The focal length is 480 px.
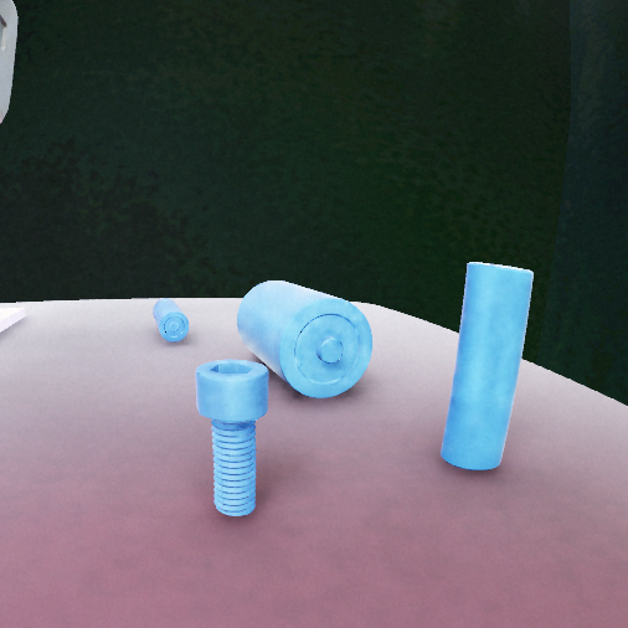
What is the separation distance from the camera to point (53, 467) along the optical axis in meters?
0.09

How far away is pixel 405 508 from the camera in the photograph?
9.0 cm

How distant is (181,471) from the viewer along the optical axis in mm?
99

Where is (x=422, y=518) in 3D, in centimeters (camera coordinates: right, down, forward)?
(2.2, 4.0, 8.6)

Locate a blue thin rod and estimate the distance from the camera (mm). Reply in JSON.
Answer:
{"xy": [173, 328], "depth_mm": 217}

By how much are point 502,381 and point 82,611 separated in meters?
0.09

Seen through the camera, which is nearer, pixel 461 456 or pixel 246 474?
pixel 246 474

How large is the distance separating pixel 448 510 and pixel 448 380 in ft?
0.34

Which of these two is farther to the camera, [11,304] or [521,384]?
[11,304]

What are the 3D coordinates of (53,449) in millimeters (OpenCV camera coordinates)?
(-64, 32, 102)

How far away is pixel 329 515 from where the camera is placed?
0.281 ft

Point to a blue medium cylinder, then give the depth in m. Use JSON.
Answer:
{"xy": [494, 335], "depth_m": 0.100}

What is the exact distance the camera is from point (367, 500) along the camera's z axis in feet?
0.30

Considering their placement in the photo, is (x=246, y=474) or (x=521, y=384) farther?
(x=521, y=384)

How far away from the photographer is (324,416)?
0.14 metres

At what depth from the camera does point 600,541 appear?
0.08 meters

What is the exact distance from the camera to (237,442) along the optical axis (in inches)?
3.15

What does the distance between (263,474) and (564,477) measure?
2.95 inches

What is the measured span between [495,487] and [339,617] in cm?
5.6

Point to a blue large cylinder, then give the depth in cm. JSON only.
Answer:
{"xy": [314, 338], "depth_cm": 14.9}
